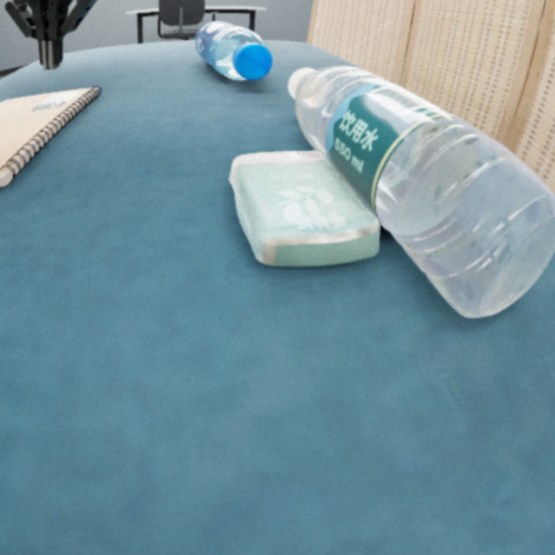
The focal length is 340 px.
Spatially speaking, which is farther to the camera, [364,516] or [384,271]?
[384,271]

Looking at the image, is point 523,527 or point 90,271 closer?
point 523,527

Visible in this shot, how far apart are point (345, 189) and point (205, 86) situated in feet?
0.911

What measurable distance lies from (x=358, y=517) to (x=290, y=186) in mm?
137

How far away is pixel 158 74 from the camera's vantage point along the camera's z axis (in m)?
0.387

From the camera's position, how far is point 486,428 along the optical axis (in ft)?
0.312

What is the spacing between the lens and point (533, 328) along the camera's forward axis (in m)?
0.125

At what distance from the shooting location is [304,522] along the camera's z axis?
0.252 ft

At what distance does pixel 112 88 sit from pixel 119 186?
10.01 inches

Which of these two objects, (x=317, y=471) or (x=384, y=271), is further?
(x=384, y=271)

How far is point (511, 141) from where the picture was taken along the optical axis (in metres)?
0.489

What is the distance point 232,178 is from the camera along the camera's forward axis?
18.2 cm

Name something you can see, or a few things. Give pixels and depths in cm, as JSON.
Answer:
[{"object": "clear water bottle", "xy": [431, 157], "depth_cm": 11.3}, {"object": "blue drink bottle", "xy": [212, 51], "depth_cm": 33.6}]

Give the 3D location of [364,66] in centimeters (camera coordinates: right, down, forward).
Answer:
(29.4, -69.1, 96.0)

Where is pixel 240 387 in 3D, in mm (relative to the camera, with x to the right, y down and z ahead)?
(-11, 35, 106)

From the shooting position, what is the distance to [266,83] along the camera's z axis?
0.368 meters

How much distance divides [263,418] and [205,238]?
0.088 m

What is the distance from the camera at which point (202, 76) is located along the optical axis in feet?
1.258
